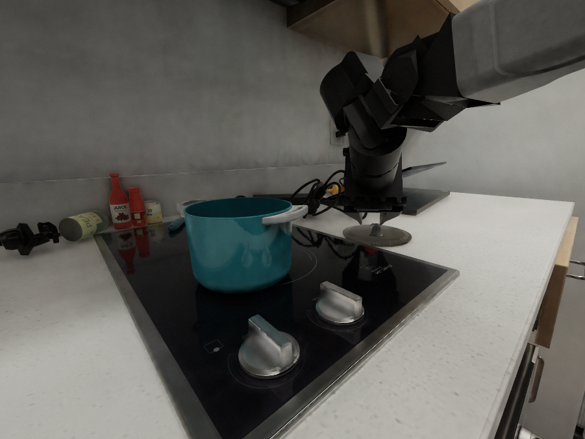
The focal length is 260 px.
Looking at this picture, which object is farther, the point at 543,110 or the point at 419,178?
the point at 419,178

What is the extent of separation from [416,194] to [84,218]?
0.798 m

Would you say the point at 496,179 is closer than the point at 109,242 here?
No

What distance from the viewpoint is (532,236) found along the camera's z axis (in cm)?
42.6

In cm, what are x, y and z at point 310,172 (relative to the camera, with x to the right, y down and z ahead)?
(6.0, -16.1, 87.6)

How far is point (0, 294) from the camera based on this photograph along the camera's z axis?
27.9 centimetres

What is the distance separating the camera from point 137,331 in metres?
0.216

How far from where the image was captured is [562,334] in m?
0.813

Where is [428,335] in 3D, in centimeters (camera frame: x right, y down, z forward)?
(10.6, 9.0, 20.3)

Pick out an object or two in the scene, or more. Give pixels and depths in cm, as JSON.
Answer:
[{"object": "green yellow container", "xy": [84, 226], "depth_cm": 44.7}, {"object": "stove knob", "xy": [349, 312], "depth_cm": 21.1}, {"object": "red bottle", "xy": [118, 220], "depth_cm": 50.9}, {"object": "grey pot lid", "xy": [382, 232], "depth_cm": 43.0}, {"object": "teal pot", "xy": [250, 251], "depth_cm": 23.9}]

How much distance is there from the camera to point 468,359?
0.179 m

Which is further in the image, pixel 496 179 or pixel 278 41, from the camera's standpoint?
pixel 496 179

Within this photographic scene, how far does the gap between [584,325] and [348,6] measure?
3.677 ft

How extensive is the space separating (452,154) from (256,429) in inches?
42.04

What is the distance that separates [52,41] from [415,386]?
69.1 cm

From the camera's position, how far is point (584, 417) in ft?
2.683

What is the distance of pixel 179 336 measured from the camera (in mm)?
201

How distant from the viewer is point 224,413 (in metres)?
0.141
